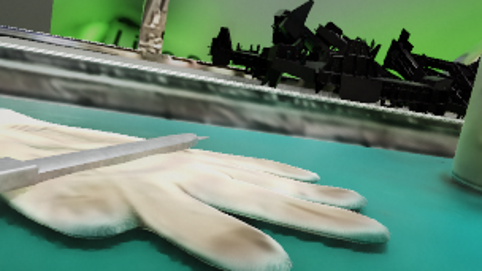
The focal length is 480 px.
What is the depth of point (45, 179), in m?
0.16
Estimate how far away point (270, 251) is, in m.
0.14
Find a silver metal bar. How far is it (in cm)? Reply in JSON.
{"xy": [13, 173], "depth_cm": 14.7}
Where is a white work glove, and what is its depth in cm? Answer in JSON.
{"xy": [173, 200], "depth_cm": 16.5}
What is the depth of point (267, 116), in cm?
41.9
